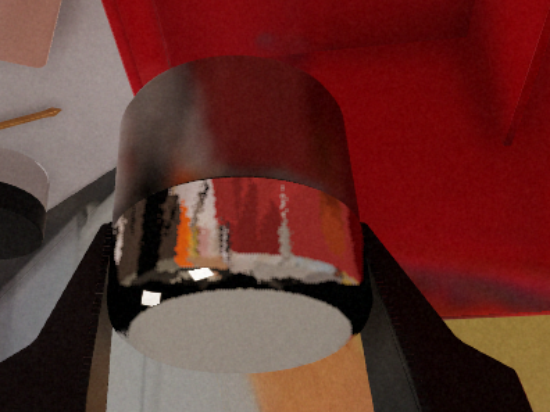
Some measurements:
Query: Please estimate how far the small pink bottle at pixel [25, 2] lies ahead of the gripper tips along its pointing axis. Report lengths in m.
Result: 0.239 meters.
Query: What's the left-right separation from the fingertips to the small pink bottle at pixel [25, 2] (m)?
Result: Left 0.090 meters.
